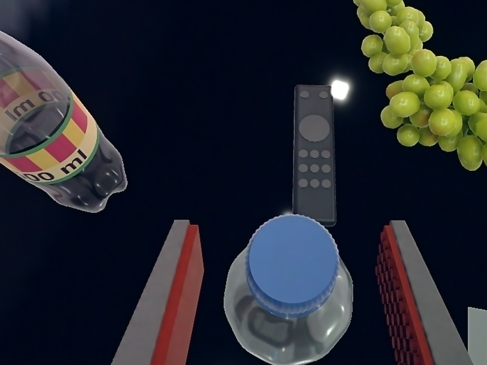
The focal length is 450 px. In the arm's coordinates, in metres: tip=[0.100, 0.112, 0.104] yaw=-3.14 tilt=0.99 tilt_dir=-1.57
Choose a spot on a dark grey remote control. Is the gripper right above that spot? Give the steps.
Dark grey remote control: pixel (312, 190)
Spot straight below the gripper: (288, 246)
Gap right in the picture ≈ 0.023 m
Gap up in the picture ≈ 0.096 m
Picture right, in the arm's axes = (cos(yaw), sin(yaw)) = (cos(-3.14), sin(-3.14)) = (-1.000, -0.002)
Picture up, in the arm's axes = (-sin(yaw), cos(yaw)) = (0.002, -1.000)
Move = gap right × picture right + gap up × picture up = 0.023 × (-1.000, -0.002) + 0.096 × (0.002, -1.000) = (-0.023, -0.096) m
Goal = tip + move = (0.100, 0.112) + (-0.023, -0.096) = (0.077, 0.016) m
Length of the move = √((-0.023)² + (-0.096)²) = 0.099 m
Lined up (within 0.02 m)? 0.099 ≥ 0.02, so no
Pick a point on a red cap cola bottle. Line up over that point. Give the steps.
Red cap cola bottle: pixel (67, 144)
Spot straight below the gripper: (288, 246)
Gap right in the picture ≈ -0.140 m
Gap up in the picture ≈ 0.088 m
Picture right, in the arm's axes = (cos(yaw), sin(yaw)) = (cos(-3.14), sin(-3.14)) = (-1.000, -0.002)
Picture up, in the arm's axes = (-sin(yaw), cos(yaw)) = (0.002, -1.000)
Move = gap right × picture right + gap up × picture up = -0.140 × (-1.000, -0.002) + 0.088 × (0.002, -1.000) = (0.140, -0.088) m
Goal = tip + move = (0.100, 0.112) + (0.140, -0.088) = (0.240, 0.024) m
Length of the move = √(0.140² + (-0.088)²) = 0.165 m
Lined up before the move (within 0.02 m)? 0.165 ≥ 0.02, so no
